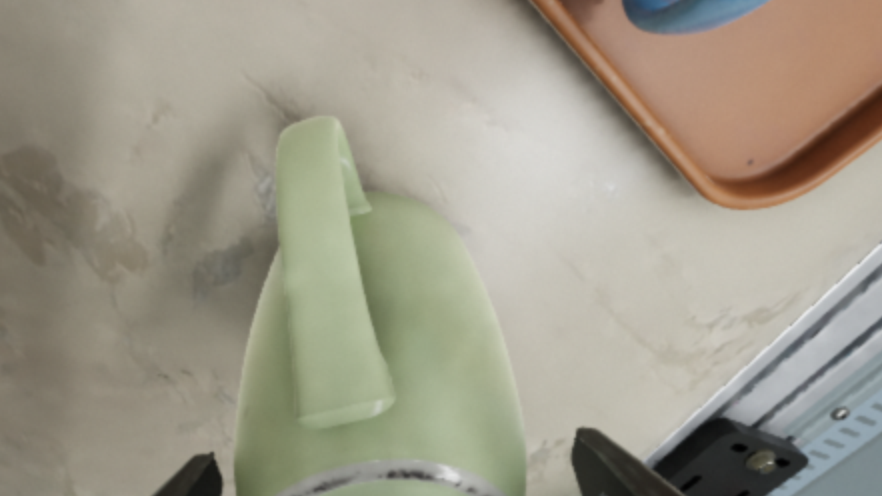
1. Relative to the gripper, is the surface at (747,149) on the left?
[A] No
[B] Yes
A
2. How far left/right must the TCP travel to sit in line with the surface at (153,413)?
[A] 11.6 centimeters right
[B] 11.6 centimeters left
B
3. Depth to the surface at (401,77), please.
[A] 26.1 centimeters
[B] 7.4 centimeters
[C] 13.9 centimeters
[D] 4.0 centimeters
C
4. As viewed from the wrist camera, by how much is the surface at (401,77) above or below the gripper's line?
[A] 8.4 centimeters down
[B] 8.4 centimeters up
B
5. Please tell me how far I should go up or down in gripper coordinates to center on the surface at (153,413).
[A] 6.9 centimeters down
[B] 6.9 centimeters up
A
